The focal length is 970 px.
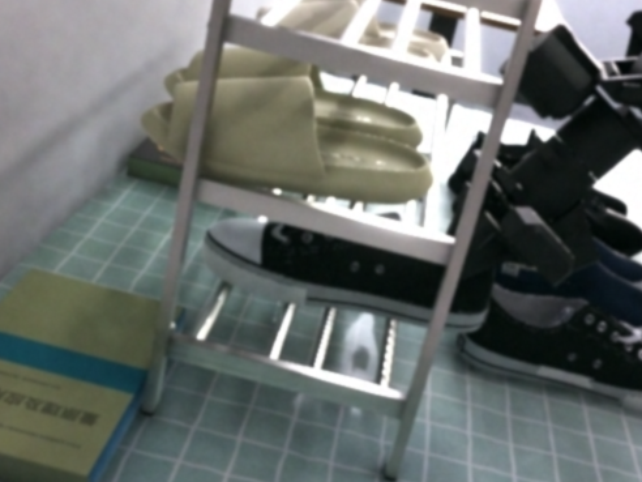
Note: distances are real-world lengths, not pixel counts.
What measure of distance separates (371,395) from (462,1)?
1.046 ft

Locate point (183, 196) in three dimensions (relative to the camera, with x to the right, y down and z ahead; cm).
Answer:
(-10.3, -3.3, 72.4)

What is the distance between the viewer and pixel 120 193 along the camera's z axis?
1.194 m

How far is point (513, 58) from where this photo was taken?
646 mm

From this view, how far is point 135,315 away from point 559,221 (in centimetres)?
39.2

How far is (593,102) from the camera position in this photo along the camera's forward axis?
0.826 meters

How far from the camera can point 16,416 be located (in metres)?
0.738

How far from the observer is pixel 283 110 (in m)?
0.731

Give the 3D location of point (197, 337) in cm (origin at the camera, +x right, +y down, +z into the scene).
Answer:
(-10.2, 7.9, 80.3)

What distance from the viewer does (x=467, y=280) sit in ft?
2.884

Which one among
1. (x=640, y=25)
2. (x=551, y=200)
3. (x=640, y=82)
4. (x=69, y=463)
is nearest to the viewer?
(x=69, y=463)

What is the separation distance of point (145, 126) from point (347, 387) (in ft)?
0.861

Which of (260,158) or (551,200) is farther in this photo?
(551,200)

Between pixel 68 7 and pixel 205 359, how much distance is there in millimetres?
385

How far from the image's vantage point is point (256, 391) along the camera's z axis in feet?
2.883

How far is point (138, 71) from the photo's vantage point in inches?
47.78

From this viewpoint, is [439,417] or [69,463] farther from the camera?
[439,417]

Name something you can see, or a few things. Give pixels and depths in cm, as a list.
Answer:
- metal shoe rack (172, 348): 78.9 cm
- black canvas shoe (566, 352): 97.0 cm
